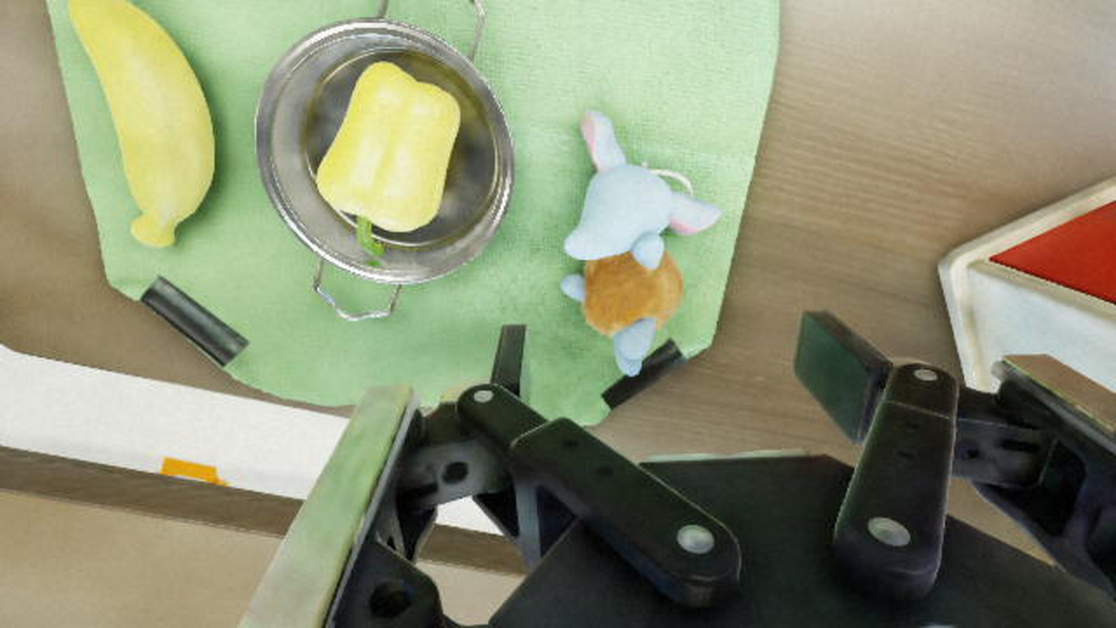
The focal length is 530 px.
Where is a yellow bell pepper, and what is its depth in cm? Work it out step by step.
Location: (377, 149)
Opposite edges: (357, 236), (425, 83)
Size in the image = sqrt((425 - 357)**2 + (236 - 83)**2) = 167 px
Physical size ~ 6.7 cm
Distance from the camera = focal length * physical size / size in the image = 530 * 6.7 / 167 = 21.3 cm
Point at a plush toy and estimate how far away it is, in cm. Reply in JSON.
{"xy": [644, 279], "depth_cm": 22.2}
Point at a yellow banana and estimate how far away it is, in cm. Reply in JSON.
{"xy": [152, 96], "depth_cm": 19.7}
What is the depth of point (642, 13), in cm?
21.8
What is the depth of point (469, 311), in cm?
26.6
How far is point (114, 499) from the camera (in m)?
0.154
